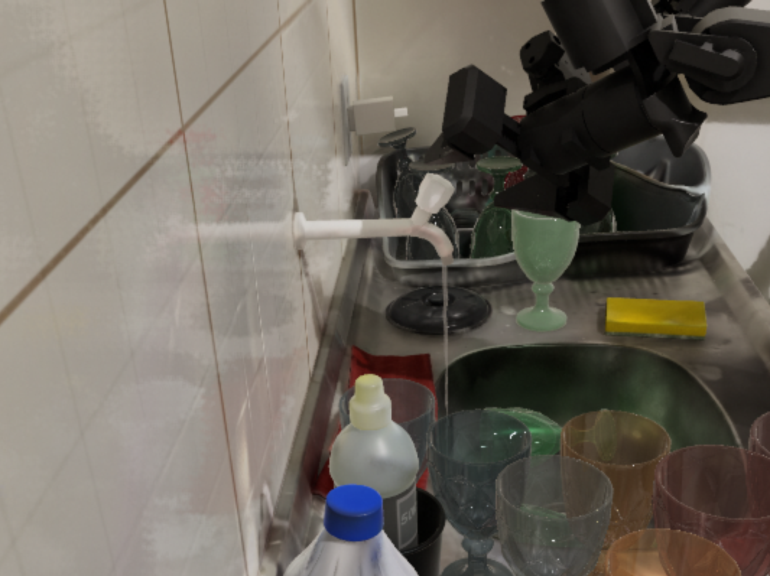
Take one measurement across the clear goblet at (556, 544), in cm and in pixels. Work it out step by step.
True size ≈ 7.1 cm
Opposite edges: (498, 533), (600, 553)
Size in pixels = √((600 - 498)² + (553 - 533)²) = 104 px
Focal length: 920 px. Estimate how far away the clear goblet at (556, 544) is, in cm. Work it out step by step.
Distance from the camera = focal length · true size / size in pixels = 920 · 7.1 / 104 = 62.8 cm
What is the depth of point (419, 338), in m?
1.20
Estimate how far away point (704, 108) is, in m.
1.45
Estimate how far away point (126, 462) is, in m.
0.43
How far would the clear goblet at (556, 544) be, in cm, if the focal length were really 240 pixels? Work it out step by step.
Distance from the camera = focal length · true size / size in pixels = 240 · 7.1 / 104 = 16.4 cm
